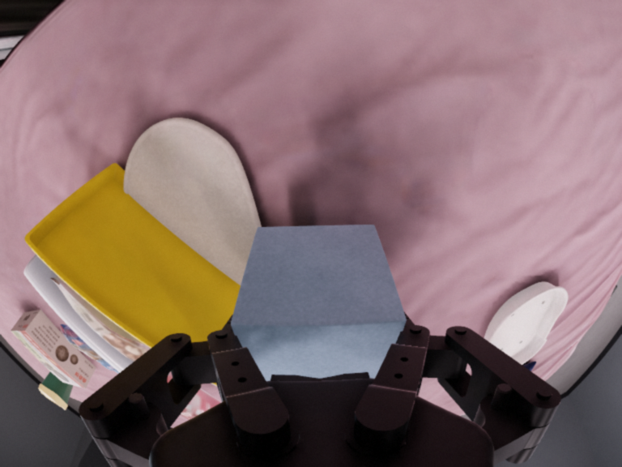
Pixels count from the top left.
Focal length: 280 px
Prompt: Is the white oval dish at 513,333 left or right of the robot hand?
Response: Right

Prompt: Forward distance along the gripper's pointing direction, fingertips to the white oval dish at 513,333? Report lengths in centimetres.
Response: About 11.0 centimetres

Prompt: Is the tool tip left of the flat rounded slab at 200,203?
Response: No

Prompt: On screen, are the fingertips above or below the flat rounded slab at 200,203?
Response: Below

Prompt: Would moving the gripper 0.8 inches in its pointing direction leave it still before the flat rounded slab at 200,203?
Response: Yes

